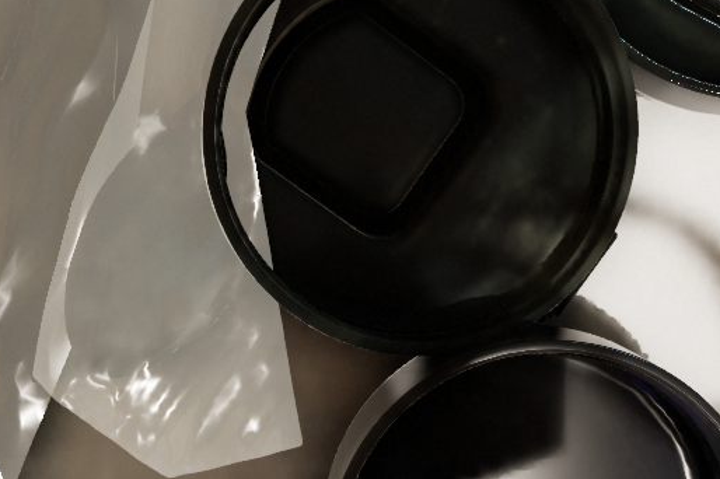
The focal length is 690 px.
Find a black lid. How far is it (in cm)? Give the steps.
Location: (488, 206)
Opposite edges: (202, 139), (638, 139)
Apparent span = 638 − 202 = 436 px
True span ≈ 9.4 cm
Depth = focal length × true span / apparent span = 690 × 9.4 / 436 = 14.9 cm
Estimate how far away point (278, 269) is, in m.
0.163
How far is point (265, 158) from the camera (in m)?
0.169
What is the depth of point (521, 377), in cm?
16.3
